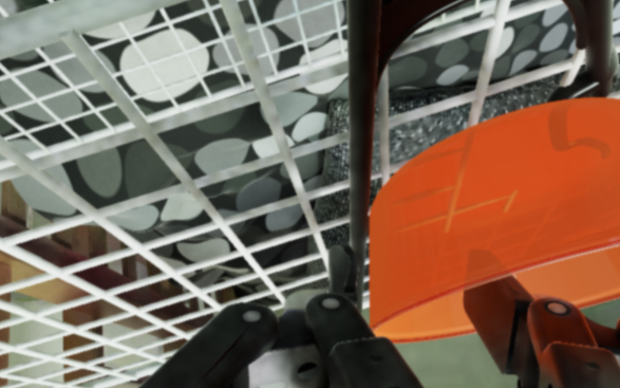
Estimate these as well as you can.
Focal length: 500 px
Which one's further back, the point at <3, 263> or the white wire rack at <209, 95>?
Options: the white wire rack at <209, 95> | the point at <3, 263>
the point at <3, 263>
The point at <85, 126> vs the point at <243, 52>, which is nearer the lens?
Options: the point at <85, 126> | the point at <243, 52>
the point at <243, 52>
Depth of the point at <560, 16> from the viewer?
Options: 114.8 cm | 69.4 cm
69.4 cm
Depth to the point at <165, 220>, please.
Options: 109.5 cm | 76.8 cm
76.8 cm
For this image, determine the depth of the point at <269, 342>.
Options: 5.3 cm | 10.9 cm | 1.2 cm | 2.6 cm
10.9 cm
